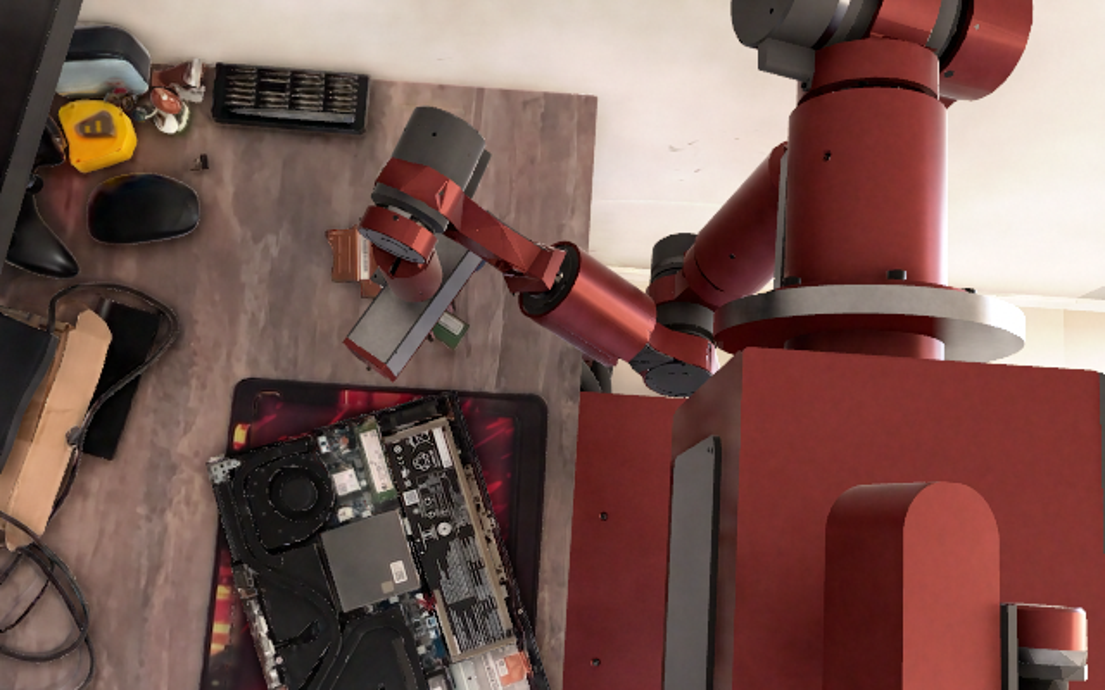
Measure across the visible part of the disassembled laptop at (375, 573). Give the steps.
Actual span ~ 25.4 cm
Opposite edges: (245, 610), (502, 539)
Apparent span = sqrt((502 - 245)**2 + (610 - 539)**2) = 267 px
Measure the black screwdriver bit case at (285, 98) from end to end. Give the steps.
Actual span ~ 16.3 cm
Opposite edges: (212, 92), (367, 105)
Apparent span = sqrt((367 - 212)**2 + (105 - 92)**2) = 156 px
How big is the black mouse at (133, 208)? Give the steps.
Actual span ~ 11.6 cm
Opposite edges: (86, 208), (199, 208)
Apparent span = 199 - 86 = 113 px
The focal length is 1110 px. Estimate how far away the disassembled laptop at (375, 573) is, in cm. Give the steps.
Distance = focal length * actual span / apparent span = 1110 * 25.4 / 267 = 105.6 cm
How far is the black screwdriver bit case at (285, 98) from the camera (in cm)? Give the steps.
Distance = focal length * actual span / apparent span = 1110 * 16.3 / 156 = 116.0 cm
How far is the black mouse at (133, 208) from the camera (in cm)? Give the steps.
Distance = focal length * actual span / apparent span = 1110 * 11.6 / 113 = 113.9 cm
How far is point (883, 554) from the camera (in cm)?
37.6
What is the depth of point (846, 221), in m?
0.62
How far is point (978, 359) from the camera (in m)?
0.67
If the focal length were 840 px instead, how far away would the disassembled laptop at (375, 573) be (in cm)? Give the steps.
Distance = focal length * actual span / apparent span = 840 * 25.4 / 267 = 79.9 cm
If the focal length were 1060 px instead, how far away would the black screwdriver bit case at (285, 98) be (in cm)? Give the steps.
Distance = focal length * actual span / apparent span = 1060 * 16.3 / 156 = 110.8 cm
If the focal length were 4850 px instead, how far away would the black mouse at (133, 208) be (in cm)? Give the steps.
Distance = focal length * actual span / apparent span = 4850 * 11.6 / 113 = 497.9 cm
